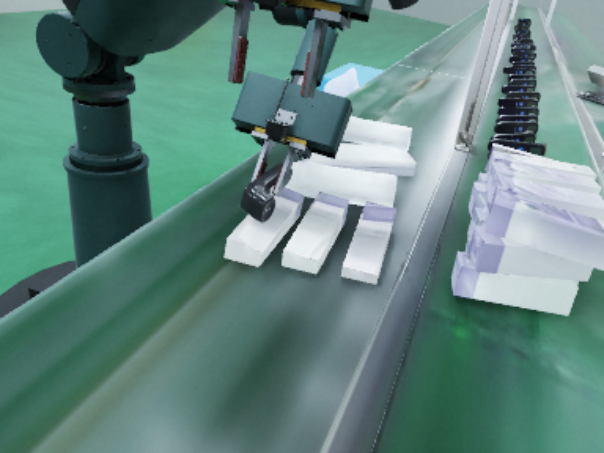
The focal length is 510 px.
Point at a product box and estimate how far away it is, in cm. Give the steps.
Position in the image: (367, 235)
Opposite edges: (352, 237), (386, 247)
Span in the image = √((386 - 352)² + (247 - 237)²) = 35 px
Actual span ≈ 5.1 cm
Depth = focal length × actual span / span in the image = 510 × 5.1 / 35 = 74.3 cm
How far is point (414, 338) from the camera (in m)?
0.60
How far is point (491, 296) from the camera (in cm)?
68.7
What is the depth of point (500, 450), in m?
0.48
